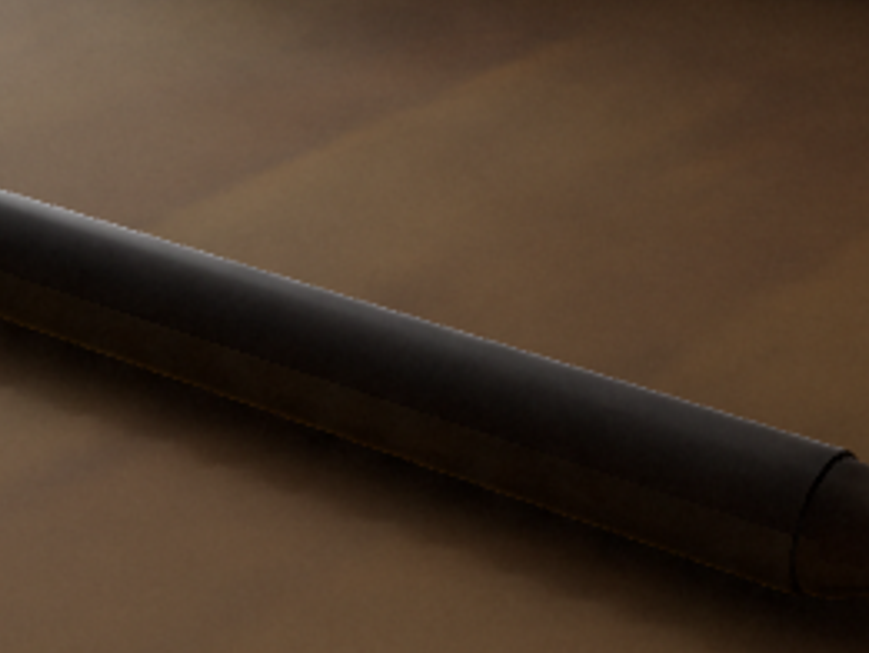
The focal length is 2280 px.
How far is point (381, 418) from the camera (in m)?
0.196
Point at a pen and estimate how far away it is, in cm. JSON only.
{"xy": [487, 428], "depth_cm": 19.0}
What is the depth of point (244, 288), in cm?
20.6
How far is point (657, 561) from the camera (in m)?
0.188
